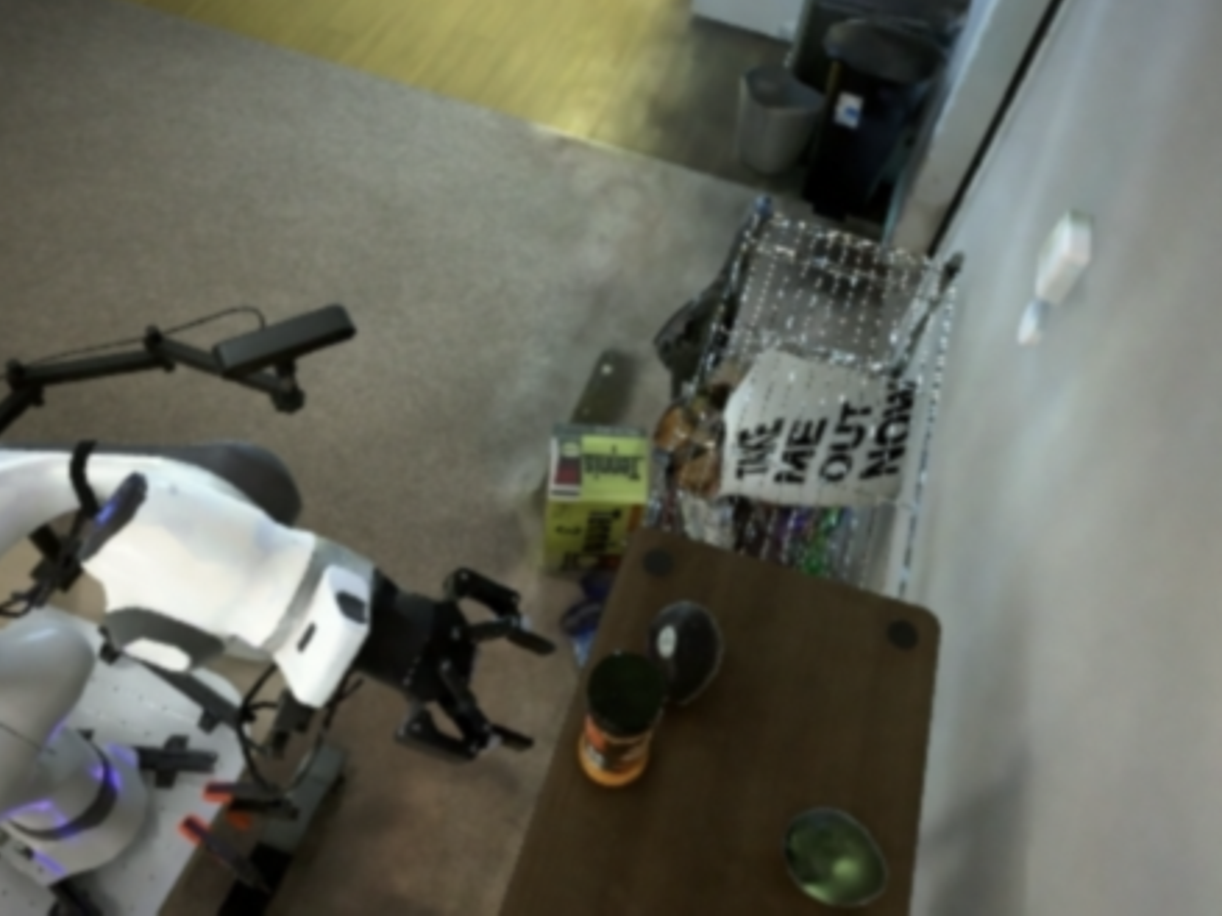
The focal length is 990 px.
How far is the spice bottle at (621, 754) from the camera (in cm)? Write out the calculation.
Physical span: about 5.4 cm
Endpoints: (579, 747), (648, 759)
Apparent span = sqrt((648 - 579)^2 + (759 - 747)^2) = 70 px
Depth = focal length * physical span / apparent span = 990 * 5.4 / 70 = 76.4 cm
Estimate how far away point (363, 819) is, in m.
2.057
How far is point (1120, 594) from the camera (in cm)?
83.0
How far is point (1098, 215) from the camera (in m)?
1.201
